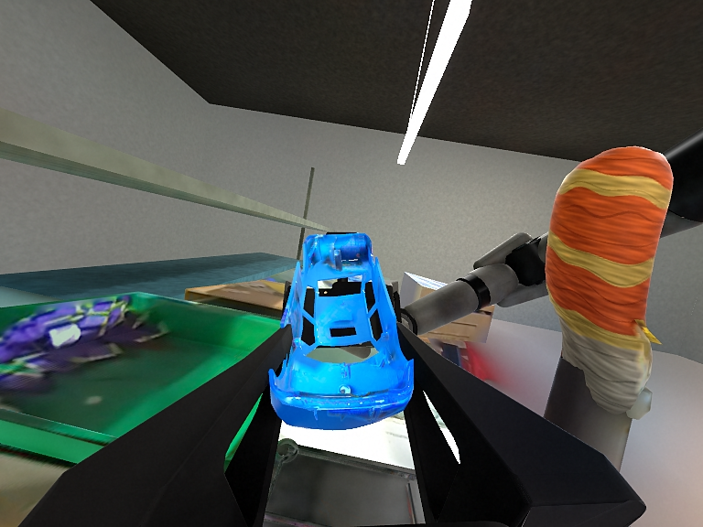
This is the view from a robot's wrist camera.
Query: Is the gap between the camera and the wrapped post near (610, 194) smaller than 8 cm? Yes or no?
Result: No
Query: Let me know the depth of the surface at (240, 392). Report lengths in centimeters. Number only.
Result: 6.0
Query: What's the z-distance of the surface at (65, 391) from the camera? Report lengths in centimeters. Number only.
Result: 37.2
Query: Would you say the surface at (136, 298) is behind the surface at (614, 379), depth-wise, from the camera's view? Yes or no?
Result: Yes
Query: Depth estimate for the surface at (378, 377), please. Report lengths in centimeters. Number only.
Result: 9.8
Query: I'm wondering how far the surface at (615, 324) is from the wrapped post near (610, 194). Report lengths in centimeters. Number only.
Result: 6.1
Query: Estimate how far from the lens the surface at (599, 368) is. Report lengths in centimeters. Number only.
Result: 11.5
